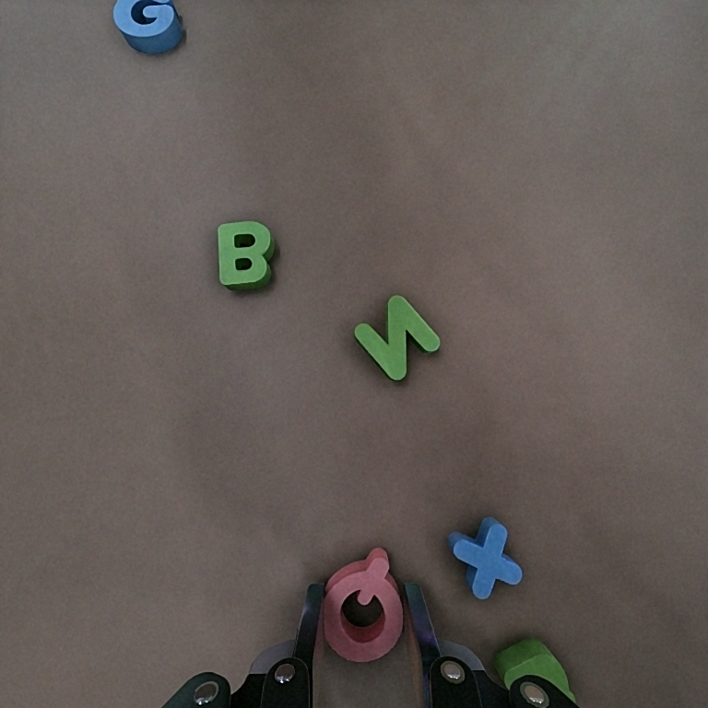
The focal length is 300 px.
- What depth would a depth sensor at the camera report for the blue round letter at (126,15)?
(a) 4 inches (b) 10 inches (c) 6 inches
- c
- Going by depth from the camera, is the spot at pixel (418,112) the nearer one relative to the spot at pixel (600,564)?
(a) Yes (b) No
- b
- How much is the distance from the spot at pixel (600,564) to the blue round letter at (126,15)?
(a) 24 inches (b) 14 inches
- b
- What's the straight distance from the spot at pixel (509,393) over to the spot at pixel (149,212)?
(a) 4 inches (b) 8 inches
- b
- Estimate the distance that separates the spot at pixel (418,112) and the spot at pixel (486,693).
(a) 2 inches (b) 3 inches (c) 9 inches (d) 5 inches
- c
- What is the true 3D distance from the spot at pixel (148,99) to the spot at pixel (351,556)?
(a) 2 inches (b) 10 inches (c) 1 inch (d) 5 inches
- b
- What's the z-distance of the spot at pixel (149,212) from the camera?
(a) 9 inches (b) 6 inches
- b
